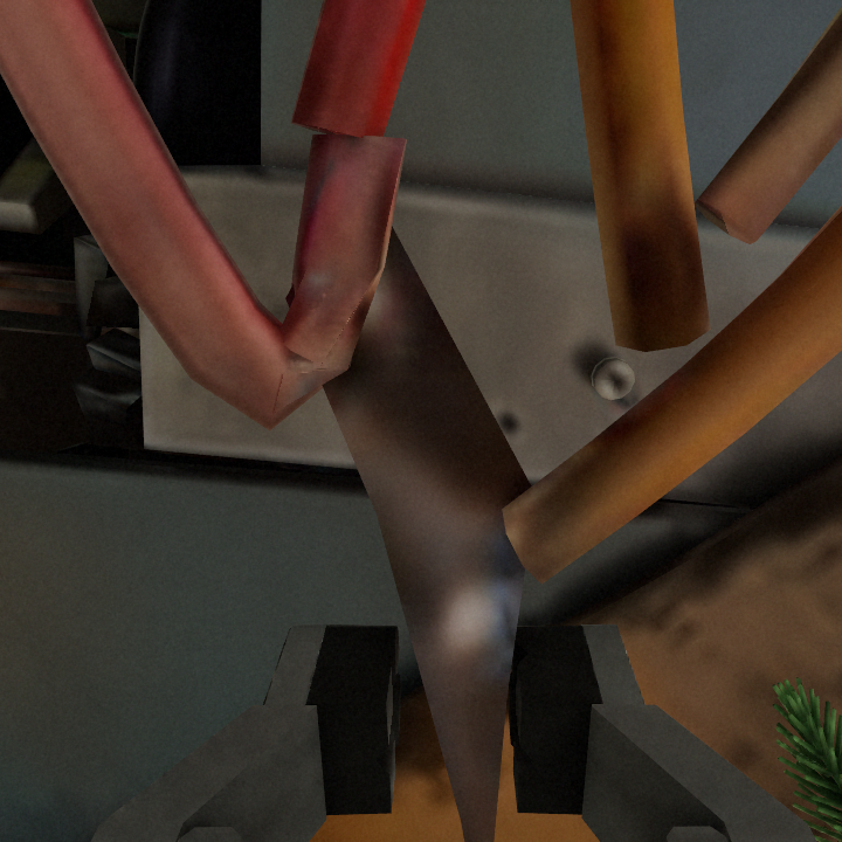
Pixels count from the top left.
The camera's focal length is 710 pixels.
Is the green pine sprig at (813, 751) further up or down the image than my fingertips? down
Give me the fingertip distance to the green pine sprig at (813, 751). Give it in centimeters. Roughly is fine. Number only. 12
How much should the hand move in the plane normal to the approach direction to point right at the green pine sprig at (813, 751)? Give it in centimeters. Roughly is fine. 9 right, then 7 down
